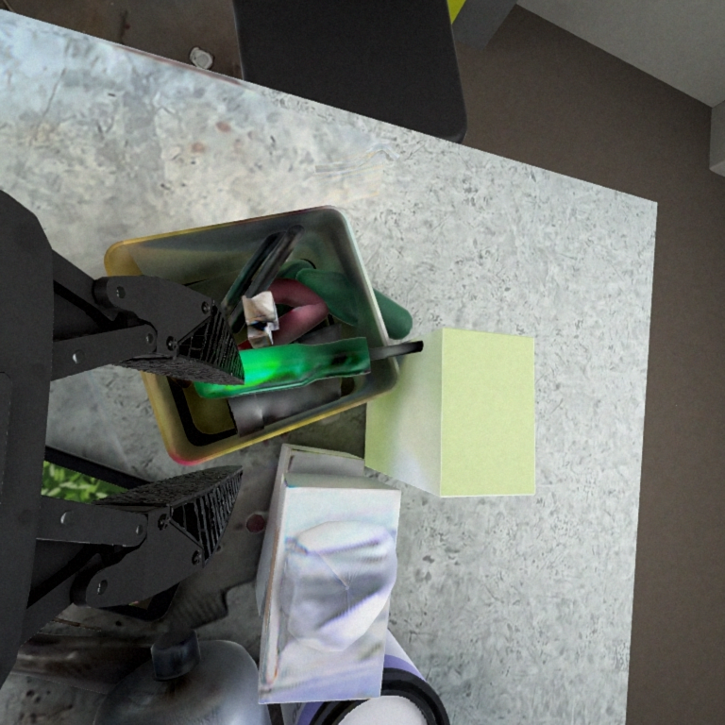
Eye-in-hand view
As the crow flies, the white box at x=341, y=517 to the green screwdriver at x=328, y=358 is 8.6 centimeters.
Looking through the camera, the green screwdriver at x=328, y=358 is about 23.7 centimeters away.
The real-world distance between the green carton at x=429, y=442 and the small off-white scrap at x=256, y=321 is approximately 12.4 centimeters.
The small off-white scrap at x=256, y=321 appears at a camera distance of 25.3 centimeters.
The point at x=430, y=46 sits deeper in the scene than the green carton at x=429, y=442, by 56.8 centimeters.
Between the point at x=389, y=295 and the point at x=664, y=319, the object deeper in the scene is the point at x=664, y=319.
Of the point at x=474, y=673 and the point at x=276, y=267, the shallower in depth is the point at x=276, y=267.
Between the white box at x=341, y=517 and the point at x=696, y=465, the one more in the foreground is the white box at x=341, y=517.
